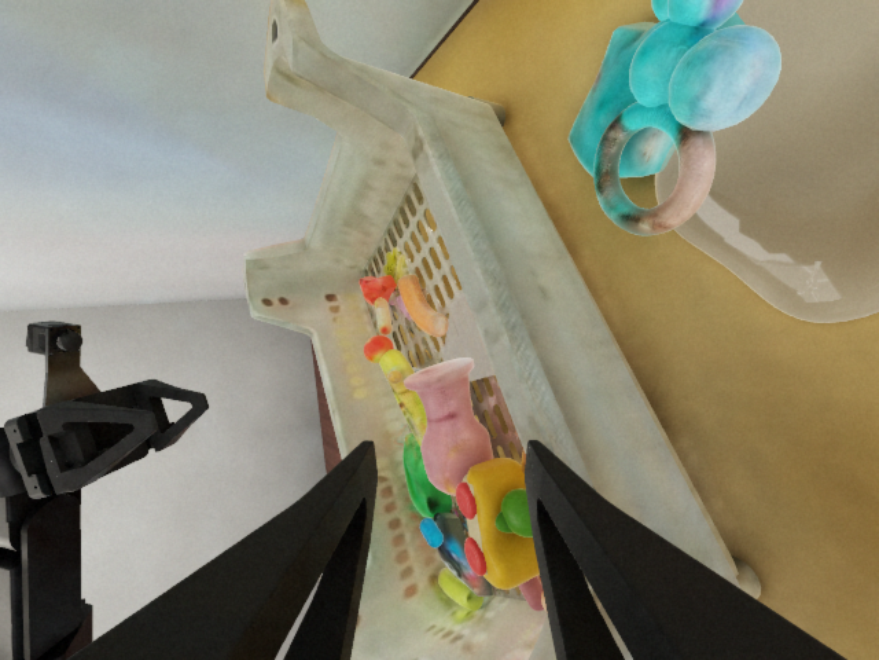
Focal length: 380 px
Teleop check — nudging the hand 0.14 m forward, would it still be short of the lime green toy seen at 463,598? No.
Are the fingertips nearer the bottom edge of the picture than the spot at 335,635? No.
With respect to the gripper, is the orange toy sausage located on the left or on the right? Measured against the claw, the orange toy sausage lies left.
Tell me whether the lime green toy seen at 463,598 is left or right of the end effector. With the gripper as reference, the lime green toy seen at 463,598 sits to the right.
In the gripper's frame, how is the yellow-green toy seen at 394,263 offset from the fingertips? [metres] The TCP reaches the yellow-green toy seen at 394,263 after a tool-frame translation of 0.052 m left, 0.022 m down and 0.284 m forward.
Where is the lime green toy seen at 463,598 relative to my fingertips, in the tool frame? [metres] In the end effector's own frame, reaching the lime green toy seen at 463,598 takes a move of 0.014 m right, 0.247 m down and 0.105 m forward.
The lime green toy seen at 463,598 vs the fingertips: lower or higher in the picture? The lime green toy seen at 463,598 is lower in the picture.
